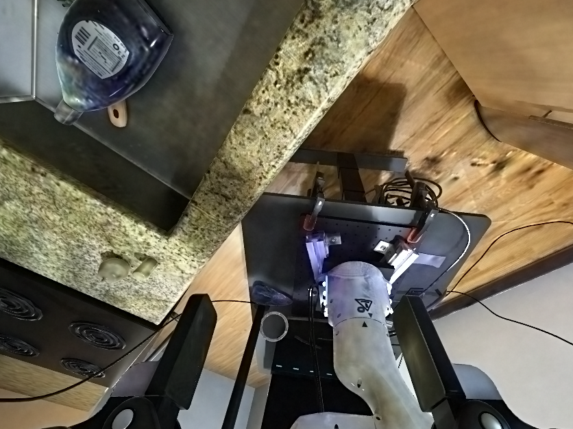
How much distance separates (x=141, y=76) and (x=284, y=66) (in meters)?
0.30

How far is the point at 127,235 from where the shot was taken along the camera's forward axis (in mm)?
500

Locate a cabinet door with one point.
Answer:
[562, 58]

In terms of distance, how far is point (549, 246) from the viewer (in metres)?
1.23

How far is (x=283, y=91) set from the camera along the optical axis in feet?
1.02

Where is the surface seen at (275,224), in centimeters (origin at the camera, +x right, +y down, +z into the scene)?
(-2.2, 3.2, 57.0)

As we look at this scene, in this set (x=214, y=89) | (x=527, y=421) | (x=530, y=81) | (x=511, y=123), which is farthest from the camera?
(x=527, y=421)

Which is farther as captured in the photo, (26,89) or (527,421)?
(527,421)

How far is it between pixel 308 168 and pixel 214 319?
1191 mm

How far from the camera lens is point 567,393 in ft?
2.88

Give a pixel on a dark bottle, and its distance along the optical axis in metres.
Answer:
[101, 44], 0.410 metres

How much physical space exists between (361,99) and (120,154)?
95.4 centimetres

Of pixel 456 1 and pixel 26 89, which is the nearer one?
pixel 26 89

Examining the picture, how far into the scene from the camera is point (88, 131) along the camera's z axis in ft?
1.84

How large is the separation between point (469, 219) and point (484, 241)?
3.860 ft

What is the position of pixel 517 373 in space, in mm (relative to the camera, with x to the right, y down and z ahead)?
(1301, 899, 1049)

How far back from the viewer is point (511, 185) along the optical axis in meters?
1.10

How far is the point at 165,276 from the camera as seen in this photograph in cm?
55.9

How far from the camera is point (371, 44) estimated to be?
0.27 meters
